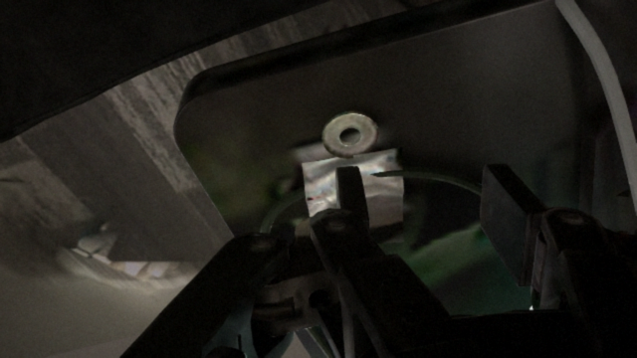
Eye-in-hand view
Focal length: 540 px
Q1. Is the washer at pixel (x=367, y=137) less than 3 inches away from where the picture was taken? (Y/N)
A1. N

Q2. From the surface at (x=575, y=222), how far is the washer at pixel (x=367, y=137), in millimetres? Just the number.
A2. 92

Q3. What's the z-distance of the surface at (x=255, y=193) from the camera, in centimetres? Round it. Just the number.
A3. 23

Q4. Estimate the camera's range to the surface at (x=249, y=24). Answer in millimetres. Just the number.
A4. 147

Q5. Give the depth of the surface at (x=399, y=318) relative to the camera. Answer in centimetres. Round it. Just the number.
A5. 8

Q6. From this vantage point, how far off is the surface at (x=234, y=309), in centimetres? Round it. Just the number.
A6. 10

